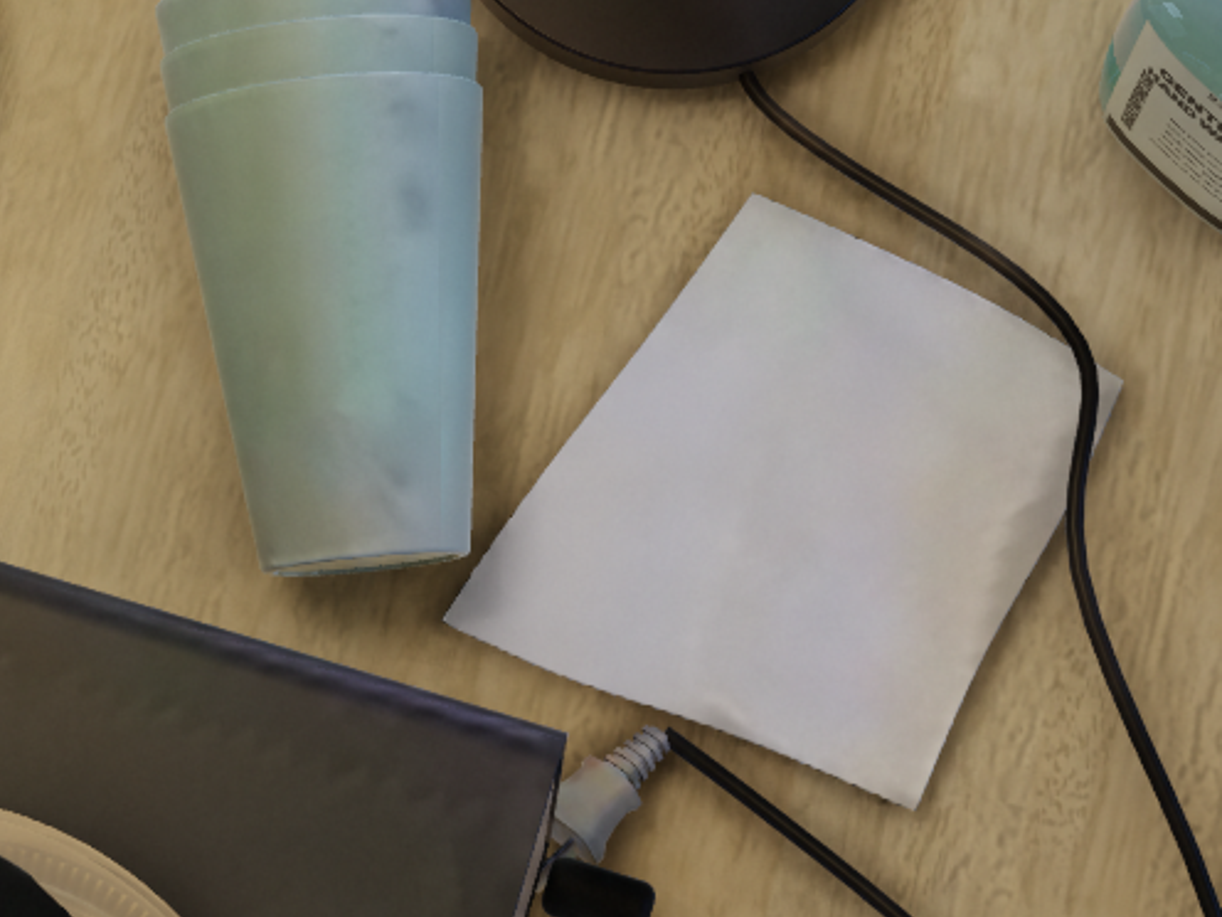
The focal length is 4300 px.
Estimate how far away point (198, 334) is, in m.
1.214
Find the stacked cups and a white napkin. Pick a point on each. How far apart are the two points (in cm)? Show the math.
Stacked cups: pixel (343, 395), depth: about 113.8 cm
White napkin: pixel (917, 459), depth: about 118.6 cm
Difference in the image plane: about 16.1 cm
Depth difference = 118.6 - 113.8 = 4.8 cm
Distance = sqrt(difference in the image plane^2 + depth difference^2) = sqrt(16.1^2 + 4.8^2) = 16.8 cm
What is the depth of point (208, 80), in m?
1.159
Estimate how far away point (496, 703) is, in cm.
117.8
